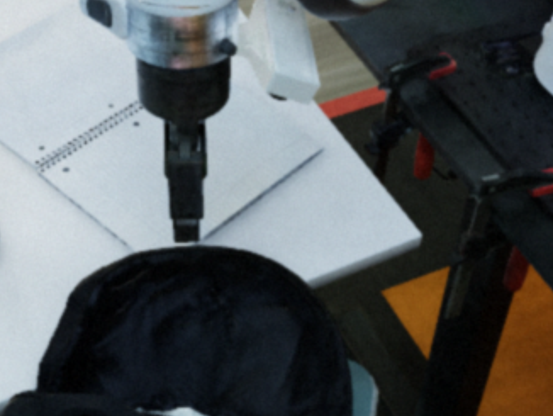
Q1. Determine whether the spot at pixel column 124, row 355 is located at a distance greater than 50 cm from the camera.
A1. Yes

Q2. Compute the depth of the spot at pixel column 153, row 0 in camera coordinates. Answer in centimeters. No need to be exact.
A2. The spot at pixel column 153, row 0 sits about 84 cm away.

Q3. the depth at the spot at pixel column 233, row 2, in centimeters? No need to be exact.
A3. Roughly 87 cm.

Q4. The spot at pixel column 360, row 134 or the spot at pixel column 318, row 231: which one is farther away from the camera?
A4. The spot at pixel column 360, row 134 lies farther out.

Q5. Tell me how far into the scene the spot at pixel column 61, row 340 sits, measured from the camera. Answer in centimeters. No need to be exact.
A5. It's 112 cm away.

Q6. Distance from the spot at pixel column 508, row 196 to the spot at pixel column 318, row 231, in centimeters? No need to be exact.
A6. About 21 cm, straight-line.

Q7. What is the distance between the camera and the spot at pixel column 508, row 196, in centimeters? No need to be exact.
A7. About 129 cm.

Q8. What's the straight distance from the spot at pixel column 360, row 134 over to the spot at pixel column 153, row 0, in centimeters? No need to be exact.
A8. My estimate is 161 cm.

